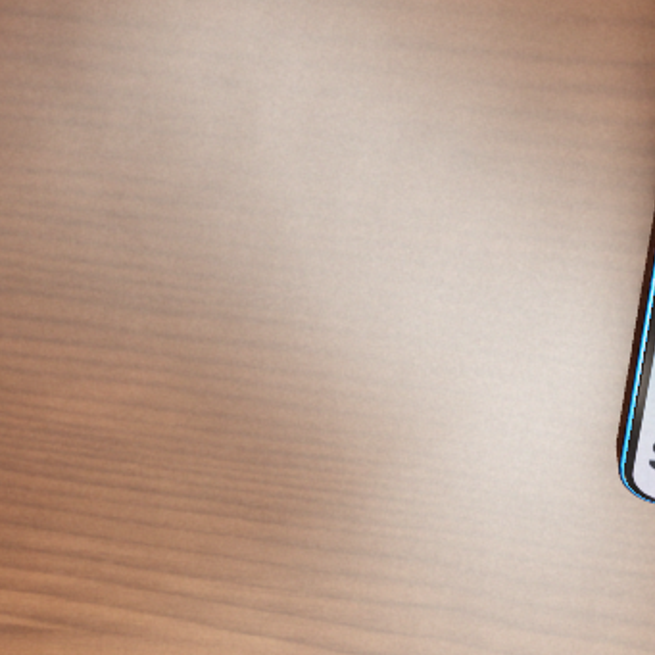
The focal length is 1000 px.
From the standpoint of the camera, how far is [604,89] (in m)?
0.147

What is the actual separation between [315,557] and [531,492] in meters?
0.052

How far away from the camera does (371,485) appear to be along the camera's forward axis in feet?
0.694

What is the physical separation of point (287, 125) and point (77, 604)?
0.472ft

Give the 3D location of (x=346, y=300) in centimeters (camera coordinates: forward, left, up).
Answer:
(18.1, -0.4, 0.5)

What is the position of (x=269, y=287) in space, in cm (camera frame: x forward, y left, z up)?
(18.1, 1.0, 0.8)

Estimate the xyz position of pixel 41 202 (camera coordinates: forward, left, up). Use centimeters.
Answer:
(17.5, 5.0, 2.2)

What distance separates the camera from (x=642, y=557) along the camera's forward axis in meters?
0.216

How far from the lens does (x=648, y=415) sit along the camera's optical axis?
179 millimetres

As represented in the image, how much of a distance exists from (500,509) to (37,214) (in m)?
0.110

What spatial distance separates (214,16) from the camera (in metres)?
0.148

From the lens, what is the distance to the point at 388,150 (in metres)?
0.159

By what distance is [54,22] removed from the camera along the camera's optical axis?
0.500ft

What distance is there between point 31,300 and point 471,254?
83 mm

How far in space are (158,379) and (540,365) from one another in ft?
0.242

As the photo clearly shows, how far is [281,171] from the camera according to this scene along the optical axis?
0.165 m

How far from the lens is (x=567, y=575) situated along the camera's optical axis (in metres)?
0.222

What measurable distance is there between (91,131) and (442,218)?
0.060 metres
